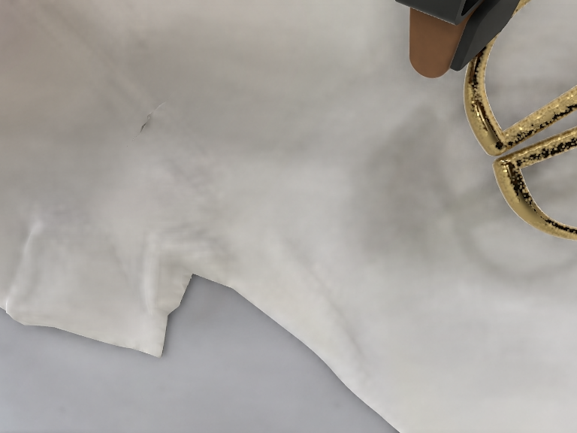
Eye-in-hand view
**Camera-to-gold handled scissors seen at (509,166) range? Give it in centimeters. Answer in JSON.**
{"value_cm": 10.3}

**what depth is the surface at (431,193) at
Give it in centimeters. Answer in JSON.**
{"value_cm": 13.8}

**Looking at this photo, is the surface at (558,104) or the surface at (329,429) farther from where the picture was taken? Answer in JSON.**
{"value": "surface at (329,429)"}

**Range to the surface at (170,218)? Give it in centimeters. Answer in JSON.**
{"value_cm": 13.6}

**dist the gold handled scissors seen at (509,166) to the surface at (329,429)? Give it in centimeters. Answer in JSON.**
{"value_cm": 17.3}

